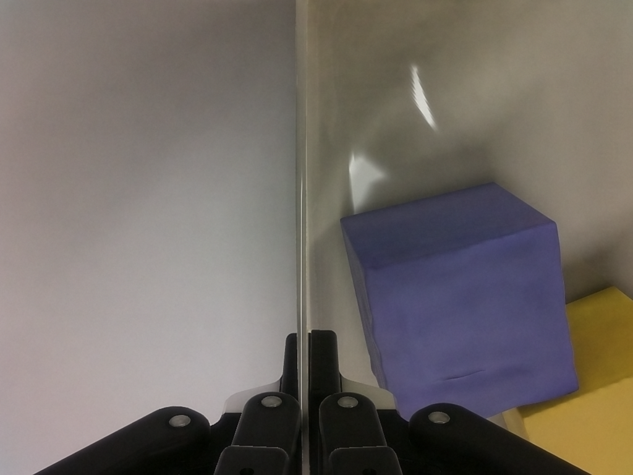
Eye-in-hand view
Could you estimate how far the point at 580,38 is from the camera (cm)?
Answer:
about 26.5 centimeters
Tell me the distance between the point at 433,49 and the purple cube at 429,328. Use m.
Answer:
about 0.101 meters
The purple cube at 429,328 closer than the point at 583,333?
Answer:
yes
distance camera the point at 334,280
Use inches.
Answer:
about 11.2 inches
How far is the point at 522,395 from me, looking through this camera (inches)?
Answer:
about 9.4 inches
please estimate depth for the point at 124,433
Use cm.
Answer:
about 14.4 centimeters
